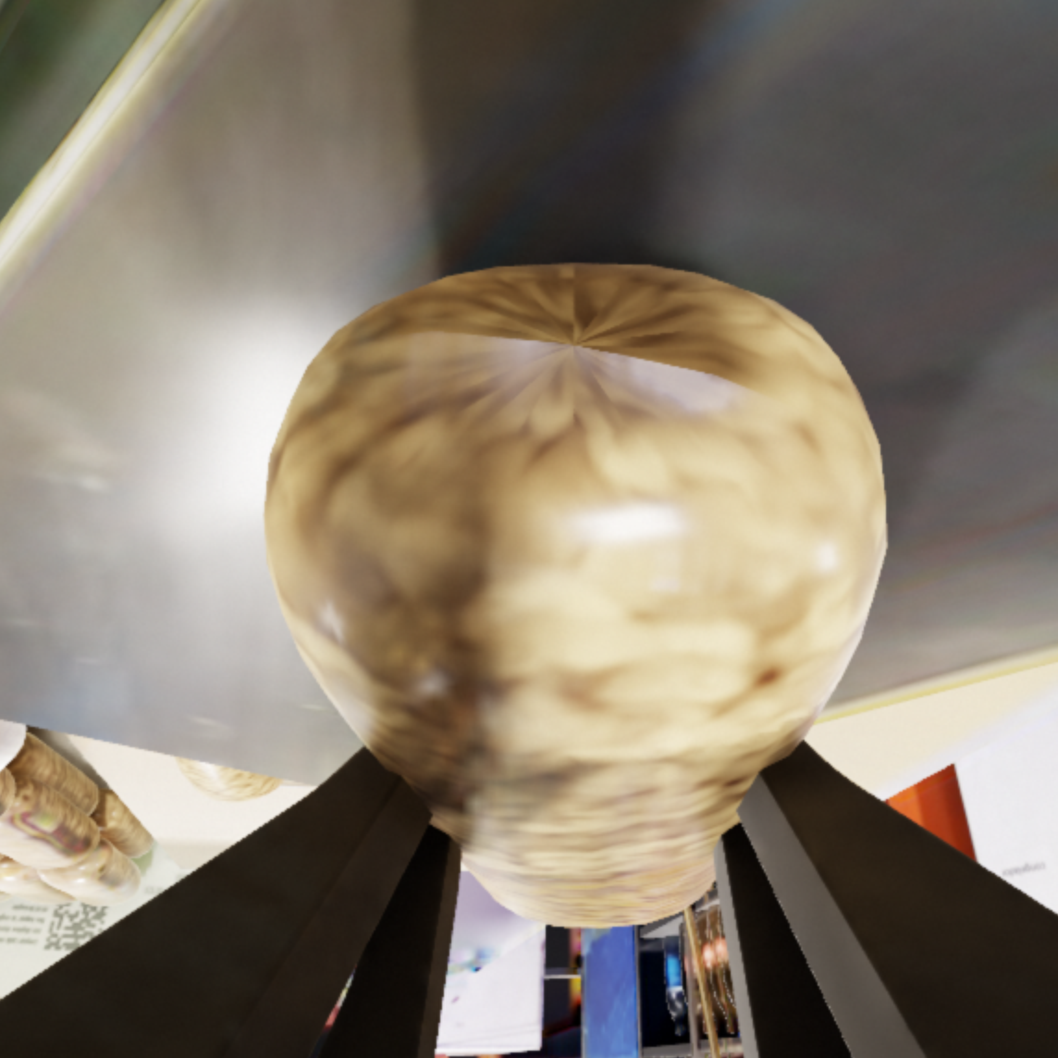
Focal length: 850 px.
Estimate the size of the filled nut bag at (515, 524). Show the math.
Physical size ≈ 4.6 cm
Endpoints: (296, 386), (817, 716)
Size in the image = √((817 - 296)² + (716 - 386)²) = 617 px
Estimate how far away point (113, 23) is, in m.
0.079
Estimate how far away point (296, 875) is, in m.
0.062
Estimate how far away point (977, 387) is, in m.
0.097
